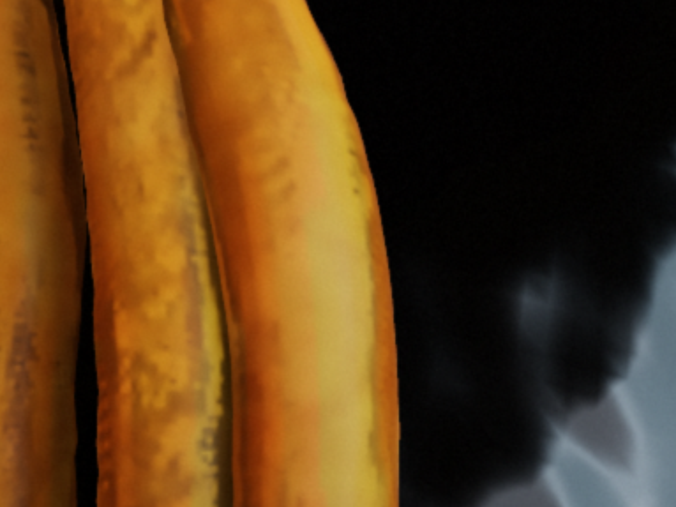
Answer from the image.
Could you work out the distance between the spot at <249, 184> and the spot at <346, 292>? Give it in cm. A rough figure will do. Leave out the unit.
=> 3
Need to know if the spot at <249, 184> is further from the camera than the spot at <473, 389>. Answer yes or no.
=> no
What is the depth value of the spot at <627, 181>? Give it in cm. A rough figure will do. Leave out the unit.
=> 21
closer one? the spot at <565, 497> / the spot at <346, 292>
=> spot at <346, 292>
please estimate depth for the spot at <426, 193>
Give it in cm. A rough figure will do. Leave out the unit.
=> 21
